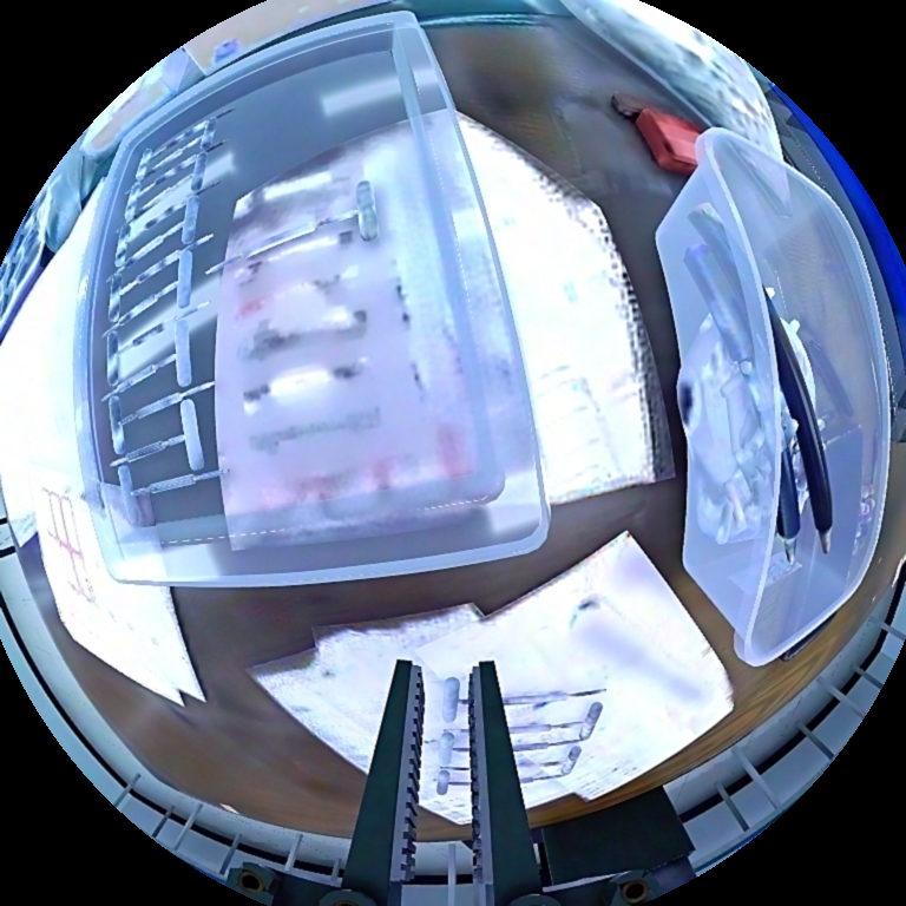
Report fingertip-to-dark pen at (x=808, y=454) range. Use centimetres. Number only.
16.5
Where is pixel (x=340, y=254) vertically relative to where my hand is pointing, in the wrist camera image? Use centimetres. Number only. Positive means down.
-13.9
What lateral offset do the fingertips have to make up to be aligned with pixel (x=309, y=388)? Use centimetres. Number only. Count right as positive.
-5.0
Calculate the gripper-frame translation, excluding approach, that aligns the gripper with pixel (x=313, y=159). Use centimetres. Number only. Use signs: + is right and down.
[-6.1, -19.5]
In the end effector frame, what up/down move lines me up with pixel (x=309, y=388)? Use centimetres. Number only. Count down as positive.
-8.7
